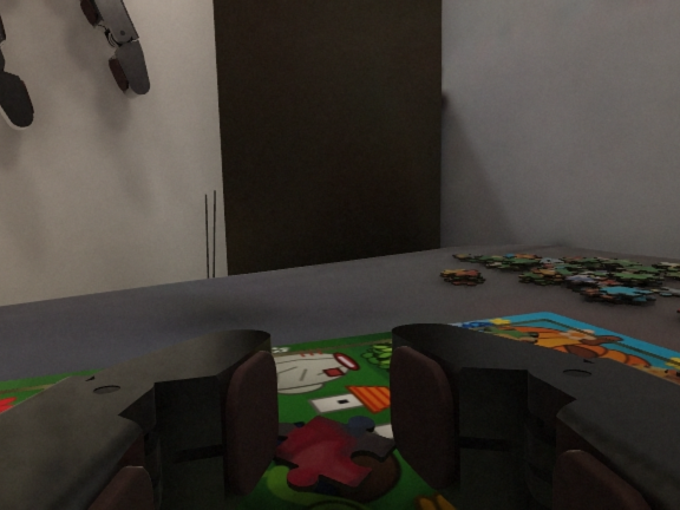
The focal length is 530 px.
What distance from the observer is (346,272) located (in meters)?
0.549

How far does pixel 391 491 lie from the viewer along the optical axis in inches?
6.45

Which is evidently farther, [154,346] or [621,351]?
[154,346]

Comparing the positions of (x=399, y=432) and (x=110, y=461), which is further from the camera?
(x=399, y=432)

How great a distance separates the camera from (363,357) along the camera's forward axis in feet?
0.934

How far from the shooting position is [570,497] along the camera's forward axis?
0.077 m

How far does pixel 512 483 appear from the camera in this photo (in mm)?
113

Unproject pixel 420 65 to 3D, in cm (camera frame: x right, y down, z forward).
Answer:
(12.4, -29.2, 82.2)

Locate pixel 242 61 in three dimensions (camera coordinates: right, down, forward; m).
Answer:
(-0.124, -0.245, 0.663)

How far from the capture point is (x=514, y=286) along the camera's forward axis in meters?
0.466

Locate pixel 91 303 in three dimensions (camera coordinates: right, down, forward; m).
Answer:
(-0.207, 0.041, 0.427)

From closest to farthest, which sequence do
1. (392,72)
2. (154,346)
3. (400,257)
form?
1. (154,346)
2. (400,257)
3. (392,72)

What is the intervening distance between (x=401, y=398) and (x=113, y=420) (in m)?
0.077

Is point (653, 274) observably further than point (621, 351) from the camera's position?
Yes

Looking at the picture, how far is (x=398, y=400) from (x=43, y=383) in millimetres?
194

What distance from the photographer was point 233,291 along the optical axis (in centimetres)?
46.8

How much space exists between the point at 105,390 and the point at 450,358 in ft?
0.240

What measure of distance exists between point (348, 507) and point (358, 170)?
655 mm

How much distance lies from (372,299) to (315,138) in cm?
37.0

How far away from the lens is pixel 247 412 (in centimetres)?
12.0

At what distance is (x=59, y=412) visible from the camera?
3.40 inches

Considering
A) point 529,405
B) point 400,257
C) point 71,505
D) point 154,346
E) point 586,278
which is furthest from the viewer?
point 400,257

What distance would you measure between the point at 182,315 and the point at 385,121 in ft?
1.685
